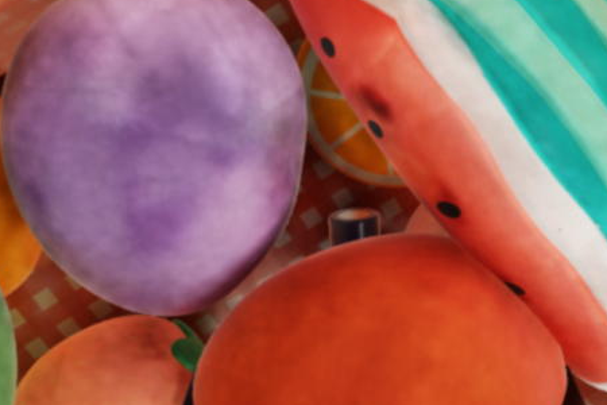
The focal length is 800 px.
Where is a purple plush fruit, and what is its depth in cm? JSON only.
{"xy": [170, 165], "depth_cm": 15.0}
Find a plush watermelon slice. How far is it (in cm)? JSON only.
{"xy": [453, 96], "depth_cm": 13.4}
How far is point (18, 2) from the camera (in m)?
0.17
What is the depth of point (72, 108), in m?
0.14
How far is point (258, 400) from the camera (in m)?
0.14
